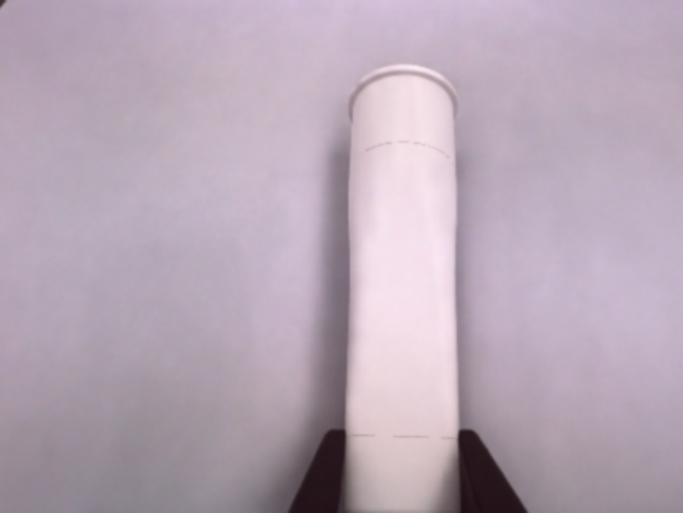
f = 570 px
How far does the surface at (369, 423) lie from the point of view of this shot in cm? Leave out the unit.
9.0

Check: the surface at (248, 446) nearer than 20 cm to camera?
yes

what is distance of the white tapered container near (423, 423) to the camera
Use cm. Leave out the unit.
8.9

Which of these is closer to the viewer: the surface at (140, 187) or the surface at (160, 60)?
surface at (140, 187)

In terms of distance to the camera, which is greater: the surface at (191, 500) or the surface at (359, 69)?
surface at (359, 69)

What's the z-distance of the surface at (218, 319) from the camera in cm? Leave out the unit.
12.1

